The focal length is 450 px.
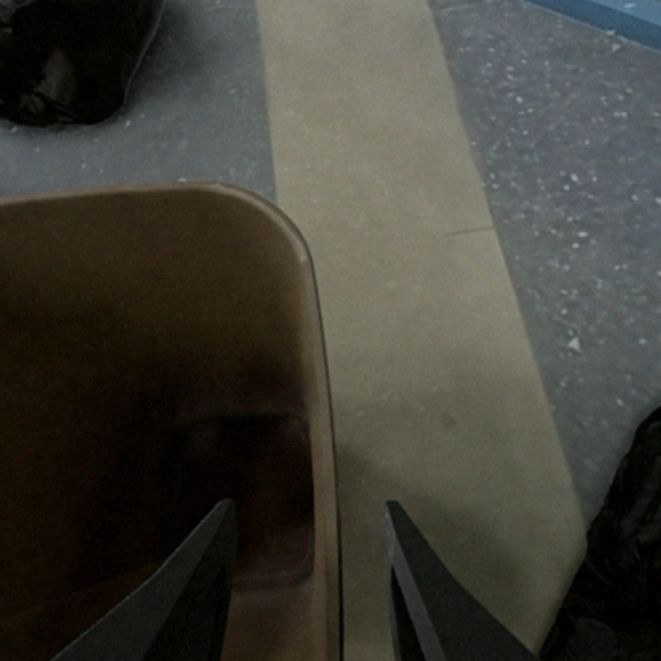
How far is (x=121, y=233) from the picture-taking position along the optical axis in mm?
173

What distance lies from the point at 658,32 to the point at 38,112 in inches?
26.19

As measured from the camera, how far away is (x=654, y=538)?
29.7cm

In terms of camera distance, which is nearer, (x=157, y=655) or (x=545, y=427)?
(x=157, y=655)

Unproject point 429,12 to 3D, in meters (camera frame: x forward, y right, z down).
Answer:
(0.540, 0.118, -0.373)

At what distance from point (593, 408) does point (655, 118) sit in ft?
1.015

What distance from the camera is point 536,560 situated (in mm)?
336

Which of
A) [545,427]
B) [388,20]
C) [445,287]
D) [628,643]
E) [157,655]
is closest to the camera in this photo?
[157,655]

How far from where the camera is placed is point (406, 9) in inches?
21.49

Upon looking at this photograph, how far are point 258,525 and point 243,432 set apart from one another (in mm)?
75

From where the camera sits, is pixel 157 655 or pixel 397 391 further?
pixel 397 391

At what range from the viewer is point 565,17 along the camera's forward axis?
516 millimetres

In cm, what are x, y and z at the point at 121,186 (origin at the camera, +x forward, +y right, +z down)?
(15.5, -7.1, -4.9)

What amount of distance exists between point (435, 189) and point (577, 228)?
0.136 m

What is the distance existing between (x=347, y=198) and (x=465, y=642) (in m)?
0.434

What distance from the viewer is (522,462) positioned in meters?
0.360

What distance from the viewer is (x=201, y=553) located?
0.089 m

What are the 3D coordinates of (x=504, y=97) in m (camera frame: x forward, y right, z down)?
(0.486, 0.186, -0.247)

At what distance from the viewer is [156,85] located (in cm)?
54.4

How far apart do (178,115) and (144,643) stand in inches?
22.17

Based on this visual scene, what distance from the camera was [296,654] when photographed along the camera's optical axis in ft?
0.648

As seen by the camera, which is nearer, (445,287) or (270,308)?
(270,308)

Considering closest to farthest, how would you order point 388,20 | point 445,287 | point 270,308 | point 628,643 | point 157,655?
point 157,655 → point 270,308 → point 628,643 → point 445,287 → point 388,20
